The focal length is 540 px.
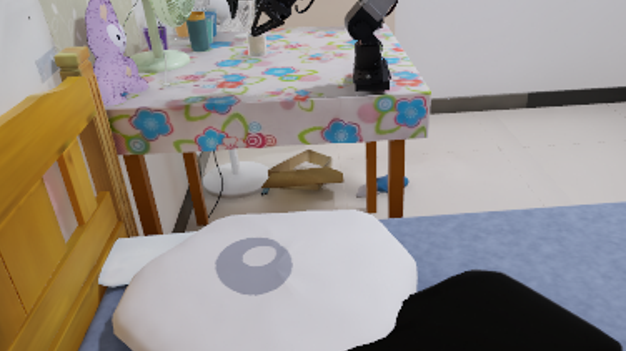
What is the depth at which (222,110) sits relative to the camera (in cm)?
128.9

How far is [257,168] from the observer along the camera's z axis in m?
2.521

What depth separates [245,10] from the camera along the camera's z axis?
2246mm

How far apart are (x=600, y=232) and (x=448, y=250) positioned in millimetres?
371

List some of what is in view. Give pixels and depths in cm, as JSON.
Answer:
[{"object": "purple plush toy", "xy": [107, 70], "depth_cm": 129.7}, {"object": "white fan", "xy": [250, 178], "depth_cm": 243.2}, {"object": "open cardboard box", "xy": [297, 182], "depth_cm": 225.7}, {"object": "dark teal cup", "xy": [202, 30], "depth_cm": 167.3}]

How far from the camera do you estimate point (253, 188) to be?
2370mm

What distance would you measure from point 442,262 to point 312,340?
0.416m

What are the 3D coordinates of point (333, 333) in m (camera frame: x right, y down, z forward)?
(0.035, 0.266, 0.891)

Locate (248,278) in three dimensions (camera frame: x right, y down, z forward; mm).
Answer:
(-121, 197, 1022)

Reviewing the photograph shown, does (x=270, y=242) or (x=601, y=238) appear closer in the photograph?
(x=270, y=242)

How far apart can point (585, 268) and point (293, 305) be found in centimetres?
64.2

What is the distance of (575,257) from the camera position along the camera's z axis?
45.36 inches

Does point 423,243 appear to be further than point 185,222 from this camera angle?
No

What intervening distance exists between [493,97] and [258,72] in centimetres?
195.4

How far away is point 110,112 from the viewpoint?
4.236 feet

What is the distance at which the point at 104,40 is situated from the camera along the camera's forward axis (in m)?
1.279

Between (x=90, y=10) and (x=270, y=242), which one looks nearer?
(x=270, y=242)

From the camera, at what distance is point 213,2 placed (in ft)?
7.009
